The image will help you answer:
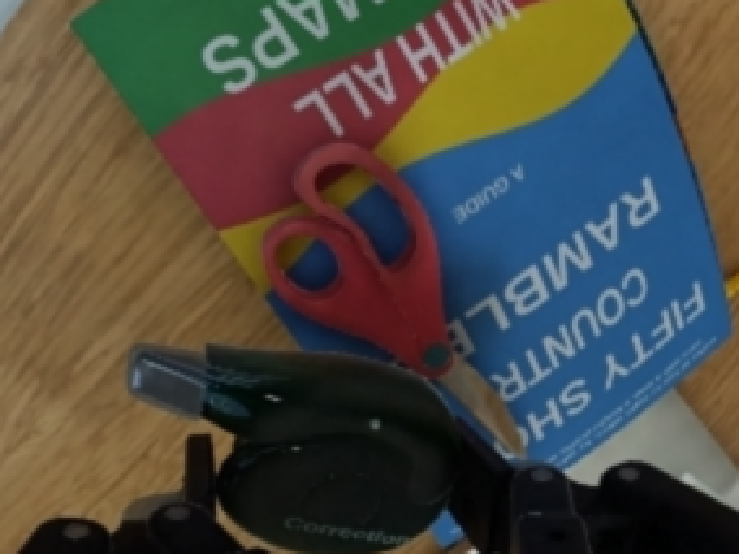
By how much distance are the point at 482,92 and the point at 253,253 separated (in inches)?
3.31

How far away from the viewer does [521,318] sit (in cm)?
21.7

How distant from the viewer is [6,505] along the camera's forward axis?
0.234 metres

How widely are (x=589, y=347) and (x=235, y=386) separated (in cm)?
14.9

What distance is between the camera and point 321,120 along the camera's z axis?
0.176 meters

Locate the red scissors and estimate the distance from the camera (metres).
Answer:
(402,313), 0.195 metres

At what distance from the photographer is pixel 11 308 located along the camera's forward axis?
0.205 metres

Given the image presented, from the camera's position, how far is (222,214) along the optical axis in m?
0.178

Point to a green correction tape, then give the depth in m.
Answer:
(316,490), 0.143 m

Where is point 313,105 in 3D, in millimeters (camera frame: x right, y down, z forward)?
(-15, -48, 174)

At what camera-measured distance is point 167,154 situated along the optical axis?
0.552 feet

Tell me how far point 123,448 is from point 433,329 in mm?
133

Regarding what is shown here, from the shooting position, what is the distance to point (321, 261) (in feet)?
0.626

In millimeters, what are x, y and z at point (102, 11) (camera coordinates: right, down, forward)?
(-69, -71, 150)

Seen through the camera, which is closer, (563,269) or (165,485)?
(563,269)

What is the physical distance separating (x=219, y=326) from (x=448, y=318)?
0.269 ft

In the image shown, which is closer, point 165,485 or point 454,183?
point 454,183

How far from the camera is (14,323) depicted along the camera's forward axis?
20.7 centimetres
